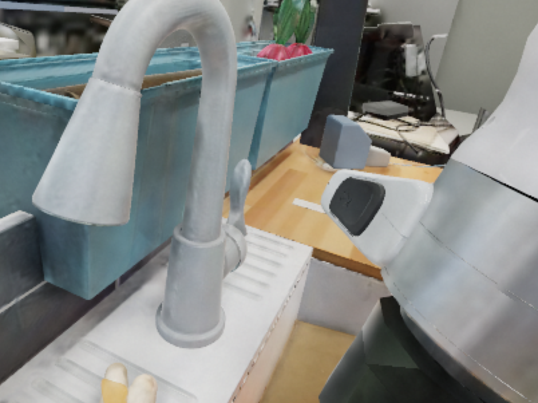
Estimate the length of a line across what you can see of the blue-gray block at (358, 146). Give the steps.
Physical span ≈ 11.0 cm
Edges: (322, 138), (389, 153)
Span in the image = √((389 − 322)² + (153 − 138)²) = 69 px
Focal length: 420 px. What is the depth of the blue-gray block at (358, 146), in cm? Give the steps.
Depth = focal length × physical span / span in the image = 420 × 11.0 / 69 = 67.0 cm
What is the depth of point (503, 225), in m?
0.107
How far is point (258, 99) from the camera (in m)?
0.394
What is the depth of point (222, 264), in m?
0.275
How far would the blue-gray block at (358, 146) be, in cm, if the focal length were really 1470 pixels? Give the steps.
Depth = focal length × physical span / span in the image = 1470 × 11.0 / 69 = 234.3 cm
